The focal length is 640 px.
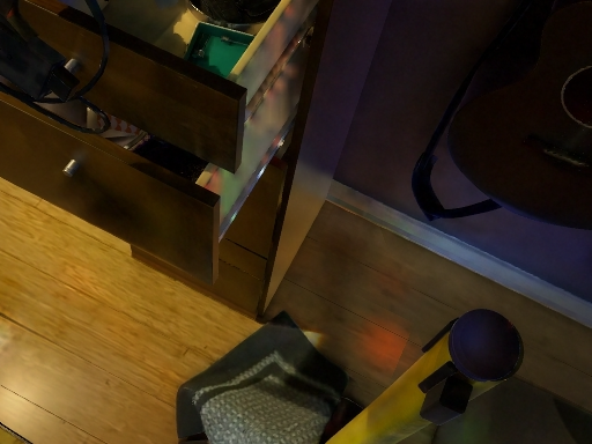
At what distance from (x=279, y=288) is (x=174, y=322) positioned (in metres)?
0.277

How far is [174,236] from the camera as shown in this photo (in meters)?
0.753

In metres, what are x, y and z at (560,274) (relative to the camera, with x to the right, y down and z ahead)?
(0.665, 0.132, 1.603)

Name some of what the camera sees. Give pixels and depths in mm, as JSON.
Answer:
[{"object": "long yellow tube", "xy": [471, 345], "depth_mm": 541}, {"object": "acoustic guitar", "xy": [538, 132], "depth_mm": 1003}, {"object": "door mat", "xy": [248, 384], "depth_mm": 1467}]

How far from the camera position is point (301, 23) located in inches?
28.86

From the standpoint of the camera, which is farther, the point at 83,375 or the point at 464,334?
the point at 83,375

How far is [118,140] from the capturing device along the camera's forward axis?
2.658 feet

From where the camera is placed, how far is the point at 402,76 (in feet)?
4.257

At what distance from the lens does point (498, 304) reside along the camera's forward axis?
1.693 m

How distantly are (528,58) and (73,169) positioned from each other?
68.7 cm

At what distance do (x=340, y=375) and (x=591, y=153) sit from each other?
2.510ft

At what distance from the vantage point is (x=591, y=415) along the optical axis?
157.3 centimetres

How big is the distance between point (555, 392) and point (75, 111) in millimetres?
1345

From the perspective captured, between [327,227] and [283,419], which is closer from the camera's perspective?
[283,419]

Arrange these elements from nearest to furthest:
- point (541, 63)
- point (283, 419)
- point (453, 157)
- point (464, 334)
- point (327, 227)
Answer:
point (464, 334) < point (541, 63) < point (453, 157) < point (283, 419) < point (327, 227)

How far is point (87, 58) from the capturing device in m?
0.597

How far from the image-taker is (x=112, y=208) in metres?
0.771

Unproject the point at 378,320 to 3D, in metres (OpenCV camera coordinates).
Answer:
(0.212, 0.253, 1.632)
